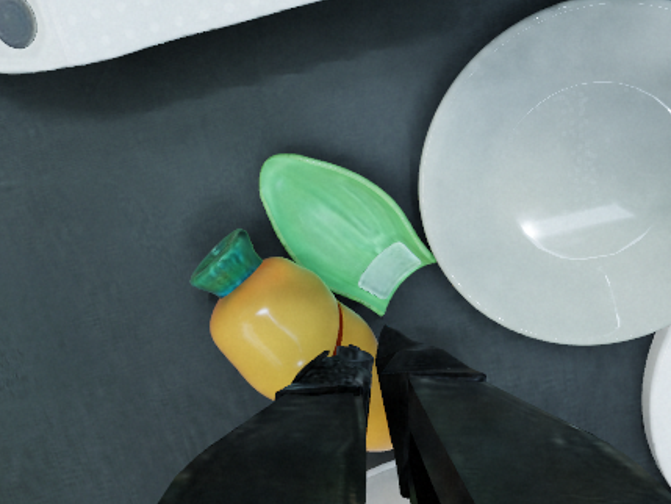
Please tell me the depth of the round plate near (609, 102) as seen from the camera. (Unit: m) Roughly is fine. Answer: 0.22m
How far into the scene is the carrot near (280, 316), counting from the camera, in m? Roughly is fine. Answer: 0.21m
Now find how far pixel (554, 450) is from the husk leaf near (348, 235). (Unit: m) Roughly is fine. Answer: 0.15m
